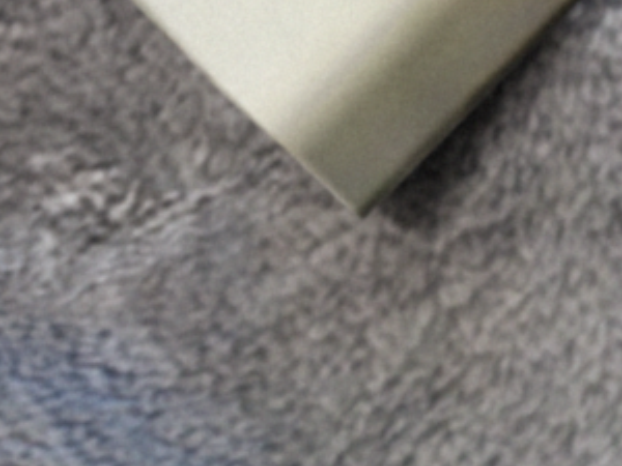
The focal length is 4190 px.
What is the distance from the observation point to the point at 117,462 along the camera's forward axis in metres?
0.451

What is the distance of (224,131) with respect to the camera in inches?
18.79

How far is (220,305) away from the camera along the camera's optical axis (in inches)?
18.23

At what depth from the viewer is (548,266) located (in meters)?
0.436

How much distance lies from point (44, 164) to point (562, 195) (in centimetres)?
7.8

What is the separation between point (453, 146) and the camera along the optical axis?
1.480 ft

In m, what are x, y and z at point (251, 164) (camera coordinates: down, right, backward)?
(-0.008, -0.007, -0.472)

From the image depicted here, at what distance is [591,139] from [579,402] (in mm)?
30

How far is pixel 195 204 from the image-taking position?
0.474 meters

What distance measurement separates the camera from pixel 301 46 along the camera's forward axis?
43.2 centimetres

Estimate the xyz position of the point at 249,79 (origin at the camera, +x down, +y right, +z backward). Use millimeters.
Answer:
(-16, -6, -434)

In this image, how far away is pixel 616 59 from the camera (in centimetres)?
43.8

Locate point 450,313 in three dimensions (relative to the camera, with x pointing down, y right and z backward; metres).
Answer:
(0.009, 0.015, -0.443)

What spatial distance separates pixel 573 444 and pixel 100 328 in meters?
0.069

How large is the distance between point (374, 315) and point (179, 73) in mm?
50

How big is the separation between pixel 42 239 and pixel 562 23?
0.072 meters

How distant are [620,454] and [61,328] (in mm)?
80

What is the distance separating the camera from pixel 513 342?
1.428ft
